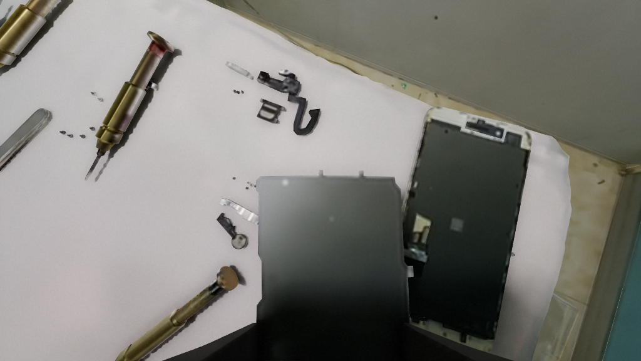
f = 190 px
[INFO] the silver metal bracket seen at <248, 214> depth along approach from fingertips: 0.04 m
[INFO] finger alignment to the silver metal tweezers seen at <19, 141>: left by 0.22 m / up by 0.10 m
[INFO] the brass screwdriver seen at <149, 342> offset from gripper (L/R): left by 0.11 m
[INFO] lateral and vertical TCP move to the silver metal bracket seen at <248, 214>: left by 0.05 m / up by 0.05 m
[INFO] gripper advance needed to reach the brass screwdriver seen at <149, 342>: 0.03 m
